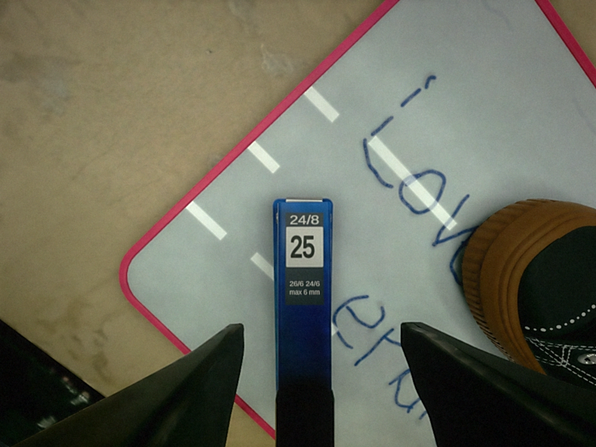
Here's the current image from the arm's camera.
> Please tell me the depth of the blue stapler @ (302, 265) as seen from the camera. (Unit: centimeters)
9.3 cm, roughly.
> Depth to pixel (331, 174), please. (Unit: centimeters)
Around 12.9 cm.
> i need the depth for pixel (31, 65)
(Unit: centimeters)
Looks like 12.7 cm.
> Could you tell me how far apart pixel (46, 432) and the blue stapler @ (302, 265) really are? (Unit: centimeters)
Straight line: 7.4 cm.
